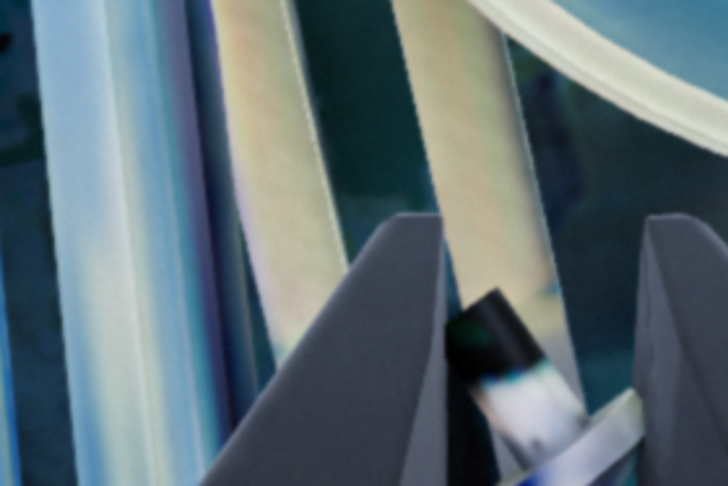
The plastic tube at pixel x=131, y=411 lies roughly 68mm from the fingertips.
